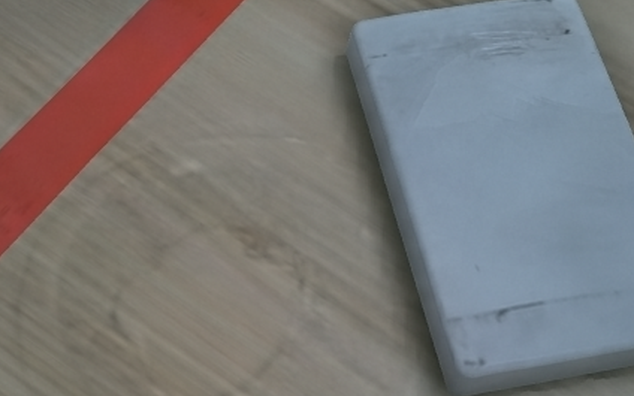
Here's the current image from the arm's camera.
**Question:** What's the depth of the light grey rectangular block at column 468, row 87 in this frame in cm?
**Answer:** 31.9 centimetres

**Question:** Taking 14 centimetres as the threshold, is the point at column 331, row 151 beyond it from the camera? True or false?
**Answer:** true

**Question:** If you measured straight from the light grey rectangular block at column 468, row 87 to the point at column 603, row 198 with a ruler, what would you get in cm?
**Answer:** 4.3 centimetres

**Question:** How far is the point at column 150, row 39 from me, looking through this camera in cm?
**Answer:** 33.3 centimetres

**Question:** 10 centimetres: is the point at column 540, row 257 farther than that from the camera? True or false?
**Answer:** true

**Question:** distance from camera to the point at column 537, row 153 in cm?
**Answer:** 31.1 centimetres

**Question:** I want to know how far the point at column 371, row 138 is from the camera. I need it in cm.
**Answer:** 32.4 centimetres

